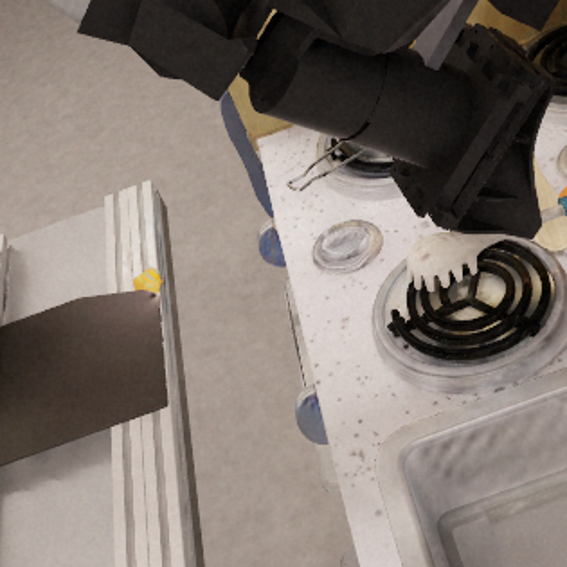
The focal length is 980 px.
depth reading for the spot at pixel (427, 17):
17.4 inches.
camera range to the spot at pixel (434, 42):
19.4 inches.
depth offset the spot at pixel (238, 240) relative to the stove knob seen at (342, 243):
41.1 inches.
estimated depth of the cooking utensil seen at (449, 251):
22.9 inches.
the spot at pixel (425, 105) z distance from camera:
19.4 inches.
camera-nearest of the spot at pixel (236, 225) and the spot at pixel (211, 562):
The spot at pixel (211, 562).
